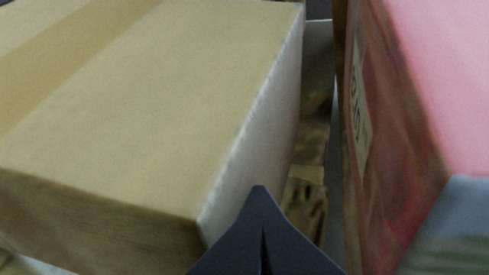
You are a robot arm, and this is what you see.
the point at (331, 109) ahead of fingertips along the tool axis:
17 centimetres
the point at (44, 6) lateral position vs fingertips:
left: 13 centimetres
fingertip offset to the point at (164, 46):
left: 4 centimetres, up: 5 centimetres, forward: 5 centimetres
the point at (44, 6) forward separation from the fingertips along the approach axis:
11 centimetres
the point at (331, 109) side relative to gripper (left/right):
right
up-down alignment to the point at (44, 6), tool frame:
up: 6 centimetres
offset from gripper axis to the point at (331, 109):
right: 7 centimetres, down: 4 centimetres
